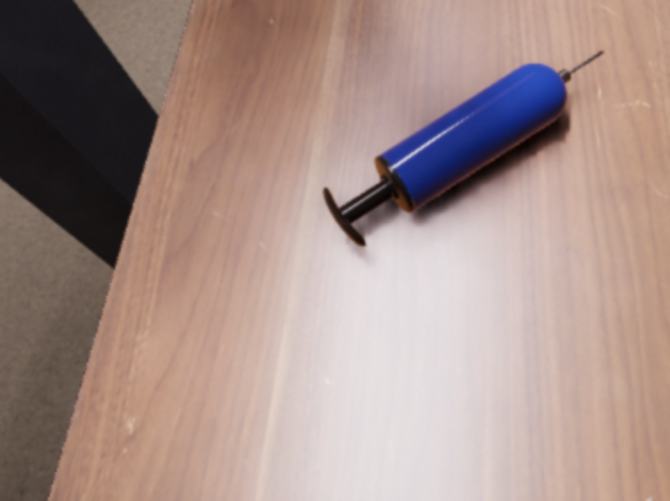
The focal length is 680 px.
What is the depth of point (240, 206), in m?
0.41
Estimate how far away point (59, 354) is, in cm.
135.7
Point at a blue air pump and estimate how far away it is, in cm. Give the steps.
Location: (406, 183)
Edge pixels: (336, 222), (563, 80)
Apparent size = sqrt((563 - 336)^2 + (222 - 80)^2) = 268 px
True size ≈ 14.4 cm
Distance from the camera = focal length * true size / apparent size = 680 * 14.4 / 268 = 36.5 cm
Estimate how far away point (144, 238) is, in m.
0.41
